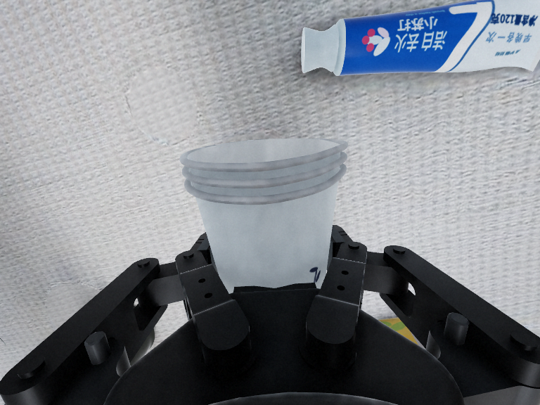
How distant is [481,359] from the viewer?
0.063 meters

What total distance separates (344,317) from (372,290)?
5.6 centimetres

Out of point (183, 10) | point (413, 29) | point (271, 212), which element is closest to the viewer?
point (271, 212)

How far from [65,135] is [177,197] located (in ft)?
0.413

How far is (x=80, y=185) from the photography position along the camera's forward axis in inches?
10.01

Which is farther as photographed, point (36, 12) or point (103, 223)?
point (103, 223)

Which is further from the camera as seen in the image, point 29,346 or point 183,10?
point 29,346

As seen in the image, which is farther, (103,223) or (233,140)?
(103,223)

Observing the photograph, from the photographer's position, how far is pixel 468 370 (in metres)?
0.061

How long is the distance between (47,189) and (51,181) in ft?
0.039

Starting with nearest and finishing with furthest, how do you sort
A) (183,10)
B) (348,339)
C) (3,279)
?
1. (348,339)
2. (183,10)
3. (3,279)

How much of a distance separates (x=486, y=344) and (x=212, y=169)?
9.2 cm

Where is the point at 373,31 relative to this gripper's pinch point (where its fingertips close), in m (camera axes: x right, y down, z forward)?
(0.072, -0.142, 0.010)

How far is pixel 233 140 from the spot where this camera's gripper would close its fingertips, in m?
0.117

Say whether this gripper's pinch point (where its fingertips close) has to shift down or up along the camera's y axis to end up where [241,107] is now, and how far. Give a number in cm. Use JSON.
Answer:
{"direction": "up", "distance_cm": 11.1}

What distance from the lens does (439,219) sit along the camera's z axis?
0.798 feet

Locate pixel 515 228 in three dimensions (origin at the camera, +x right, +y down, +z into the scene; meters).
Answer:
(0.253, 0.027, 0.241)

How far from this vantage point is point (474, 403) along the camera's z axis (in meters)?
0.056

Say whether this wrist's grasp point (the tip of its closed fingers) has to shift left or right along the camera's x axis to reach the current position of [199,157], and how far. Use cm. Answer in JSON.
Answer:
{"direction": "left", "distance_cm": 3.6}

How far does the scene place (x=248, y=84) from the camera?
8.36 inches

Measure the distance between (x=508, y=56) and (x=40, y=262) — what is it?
52.2cm

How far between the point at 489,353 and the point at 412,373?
1.03 inches

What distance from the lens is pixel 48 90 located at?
22.4 centimetres

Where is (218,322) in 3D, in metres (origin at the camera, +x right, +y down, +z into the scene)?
(-0.013, 0.031, 0.061)

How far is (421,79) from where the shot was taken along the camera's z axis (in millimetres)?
204

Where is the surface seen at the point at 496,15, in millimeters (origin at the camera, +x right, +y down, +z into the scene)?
(157, -130, 162)

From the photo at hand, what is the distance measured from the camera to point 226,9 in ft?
0.639
